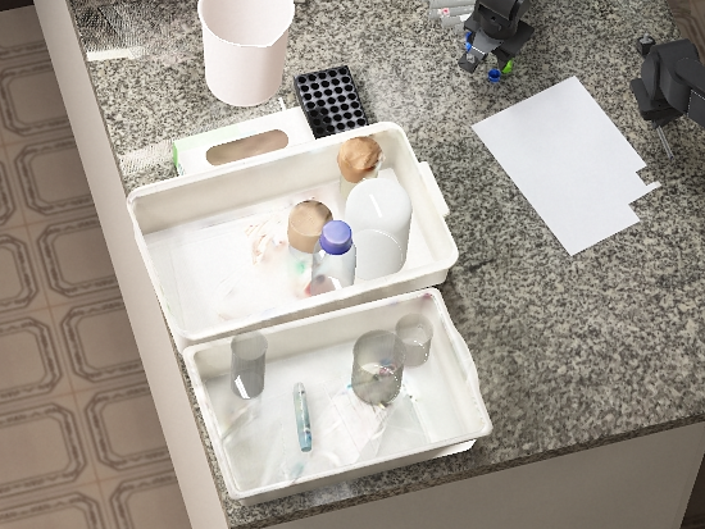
From the camera, how far is the brown covered container at (x=354, y=163) in m? Tell me briefly.
It's about 4.47 meters away.

Estimate the camera's range to the white plastic jug at (x=257, y=5). (Unit: m) Tell me briefly.
4.64 meters from the camera.

In this image, is the spot at pixel (x=117, y=14) over 10 meters away from the camera? True or false?
false

